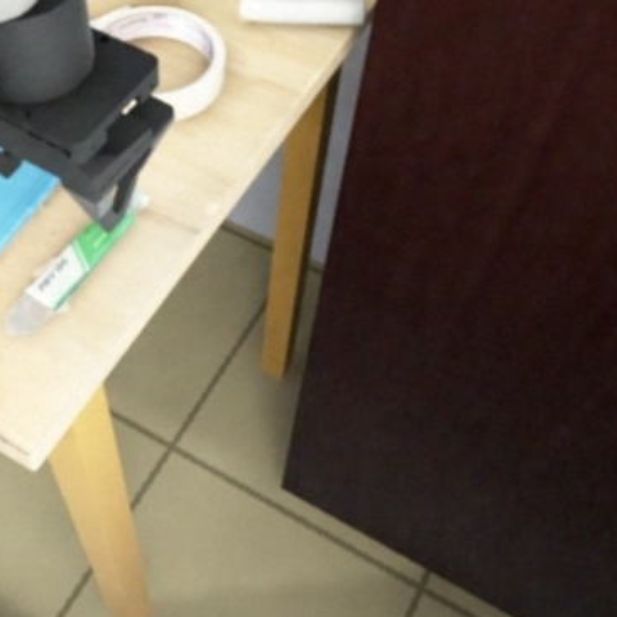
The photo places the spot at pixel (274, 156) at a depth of 139.6 cm.
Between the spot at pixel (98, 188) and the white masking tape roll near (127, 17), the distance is 27.7 cm.
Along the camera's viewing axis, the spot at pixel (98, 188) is 36.9 cm out.
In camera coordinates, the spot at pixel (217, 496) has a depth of 131.0 cm.
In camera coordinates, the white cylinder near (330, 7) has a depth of 62.5 cm.
